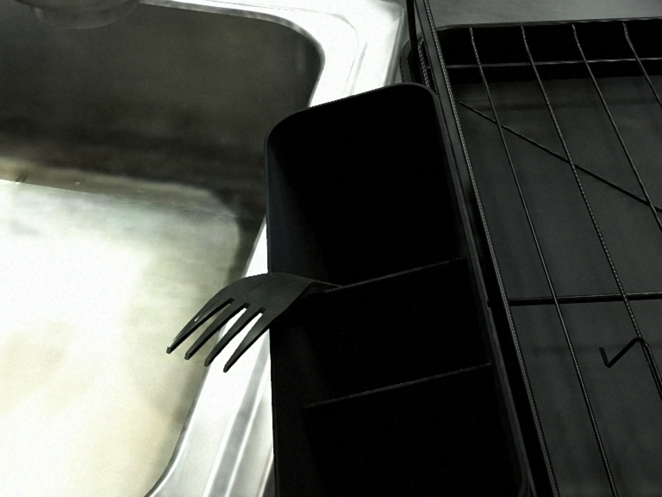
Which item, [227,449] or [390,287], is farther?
[227,449]

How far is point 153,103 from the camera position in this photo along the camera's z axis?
2.174 ft

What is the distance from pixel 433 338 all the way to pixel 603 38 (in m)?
0.283

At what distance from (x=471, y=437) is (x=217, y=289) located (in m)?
0.364

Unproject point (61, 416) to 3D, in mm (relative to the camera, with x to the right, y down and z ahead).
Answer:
(-150, 93, 546)

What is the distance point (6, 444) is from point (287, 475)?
1.161 feet

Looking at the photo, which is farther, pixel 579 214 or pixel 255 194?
pixel 255 194

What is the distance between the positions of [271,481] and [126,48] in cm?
36.6

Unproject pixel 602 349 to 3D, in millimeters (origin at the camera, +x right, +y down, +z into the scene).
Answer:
(99, 37, 359)

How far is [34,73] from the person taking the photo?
666 millimetres

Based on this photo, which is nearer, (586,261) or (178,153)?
(586,261)

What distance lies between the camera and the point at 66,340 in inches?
23.03

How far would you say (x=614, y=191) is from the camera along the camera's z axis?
0.469 metres

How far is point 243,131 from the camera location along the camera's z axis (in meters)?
0.663

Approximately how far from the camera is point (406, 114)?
1.020 feet

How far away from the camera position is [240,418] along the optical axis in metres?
0.384

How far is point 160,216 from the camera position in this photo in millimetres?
660
